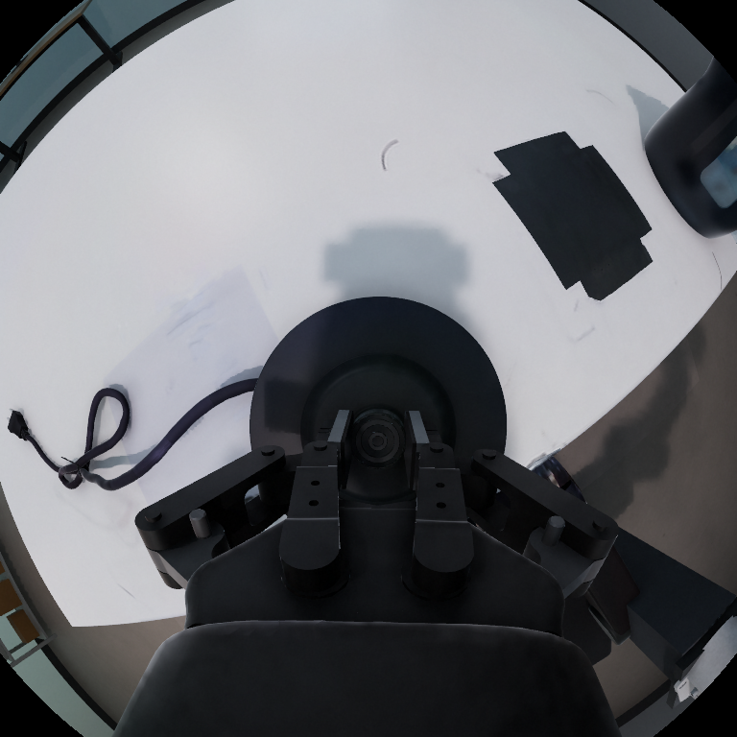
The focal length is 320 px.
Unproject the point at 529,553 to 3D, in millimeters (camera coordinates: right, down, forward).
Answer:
(44, 50, 70)

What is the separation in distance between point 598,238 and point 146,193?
407 millimetres

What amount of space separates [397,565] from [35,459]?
0.427 metres

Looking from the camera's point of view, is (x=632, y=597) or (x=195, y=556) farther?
(x=632, y=597)

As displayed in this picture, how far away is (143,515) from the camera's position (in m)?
0.066

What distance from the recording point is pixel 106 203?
0.226 metres

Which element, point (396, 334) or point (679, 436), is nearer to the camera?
point (396, 334)

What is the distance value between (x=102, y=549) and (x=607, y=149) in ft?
2.143

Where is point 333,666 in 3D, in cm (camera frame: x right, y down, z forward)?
(-0.3, 2.6, 1.9)

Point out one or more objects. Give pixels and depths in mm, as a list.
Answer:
- black power cord (130, 476): 157 mm

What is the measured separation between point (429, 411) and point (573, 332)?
13.4cm

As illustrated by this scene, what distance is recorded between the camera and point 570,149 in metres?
0.207

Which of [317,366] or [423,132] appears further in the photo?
[423,132]

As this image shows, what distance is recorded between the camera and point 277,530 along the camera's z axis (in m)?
0.070

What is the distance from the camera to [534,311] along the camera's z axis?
202 millimetres

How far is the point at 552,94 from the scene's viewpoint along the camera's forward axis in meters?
0.212

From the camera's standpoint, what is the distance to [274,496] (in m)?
0.105

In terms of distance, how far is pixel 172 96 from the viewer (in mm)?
232
